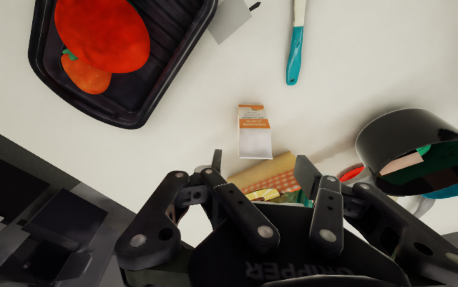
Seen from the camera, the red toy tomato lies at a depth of 172 mm.
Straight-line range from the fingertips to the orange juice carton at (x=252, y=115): 93 mm.
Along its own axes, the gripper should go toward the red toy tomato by 134 mm left and 112 mm up.
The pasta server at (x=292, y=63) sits 235 mm from the camera.
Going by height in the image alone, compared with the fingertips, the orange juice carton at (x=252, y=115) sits higher.
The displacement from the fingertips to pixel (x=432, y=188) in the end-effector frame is 269 mm right, 82 mm down and 69 mm forward.
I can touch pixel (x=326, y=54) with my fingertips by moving 99 mm right, 96 mm up and 110 mm forward.
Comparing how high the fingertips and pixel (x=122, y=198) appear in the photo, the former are higher.
